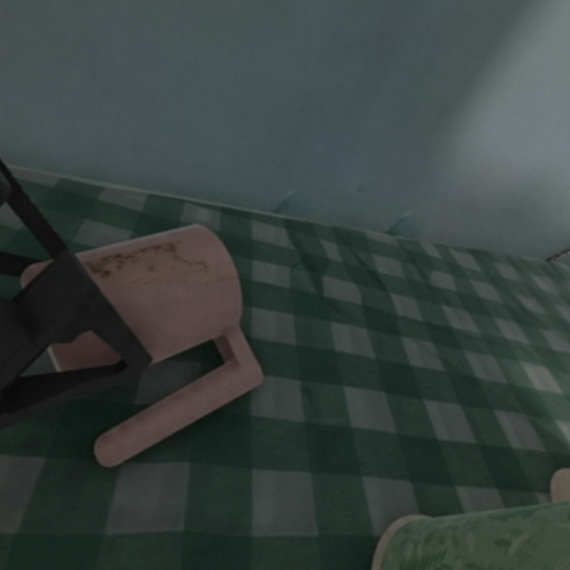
distance camera the pink cup @ (185, 302)
Answer: The distance from the camera to the pink cup @ (185, 302) comes out to 0.178 metres.
Camera distance of the spot at (155, 317)?
Answer: From where the picture was taken, the spot at (155, 317) is about 0.168 metres away.
how far away is the spot at (145, 332) from the camera in this shot
Answer: Measured from the camera, the spot at (145, 332) is 0.166 metres away.
what depth is the spot at (124, 377) at
Answer: Measured from the camera, the spot at (124, 377) is 0.151 metres away.
Based on this photo, what's the distance between the pink cup @ (185, 302) and the spot at (146, 299)?
Answer: The actual distance between the pink cup @ (185, 302) and the spot at (146, 299) is close to 0.020 metres.
what's the real distance the spot at (145, 332) to the spot at (83, 281)
Answer: Measured point to point, the spot at (145, 332) and the spot at (83, 281) are 0.078 metres apart.
